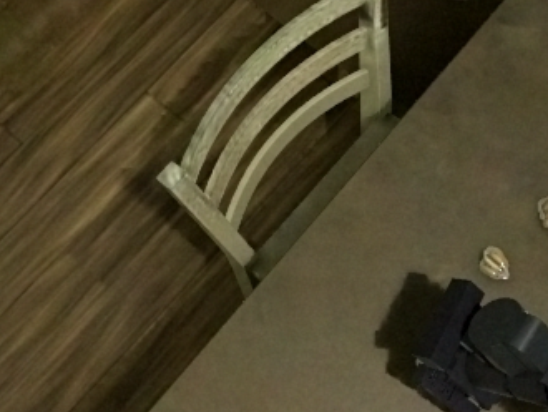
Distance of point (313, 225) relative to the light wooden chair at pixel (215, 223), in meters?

0.19

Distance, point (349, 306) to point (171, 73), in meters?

1.38

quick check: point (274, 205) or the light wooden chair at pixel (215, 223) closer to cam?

light wooden chair at pixel (215, 223)

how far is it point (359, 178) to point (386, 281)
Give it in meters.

0.15

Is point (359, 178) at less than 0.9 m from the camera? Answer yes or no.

no

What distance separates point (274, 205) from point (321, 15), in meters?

0.93

